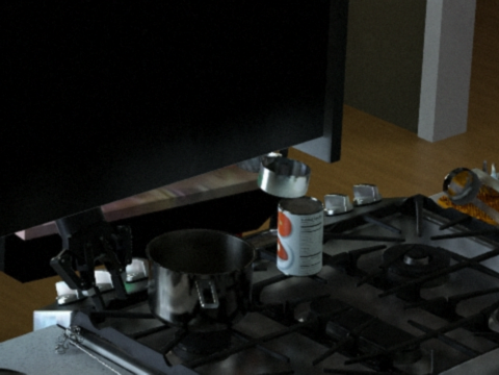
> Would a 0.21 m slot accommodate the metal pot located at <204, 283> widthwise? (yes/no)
Yes.
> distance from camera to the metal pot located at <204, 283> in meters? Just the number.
3.96
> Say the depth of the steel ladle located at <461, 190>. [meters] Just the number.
4.64
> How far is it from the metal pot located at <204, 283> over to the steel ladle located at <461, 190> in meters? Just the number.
0.81
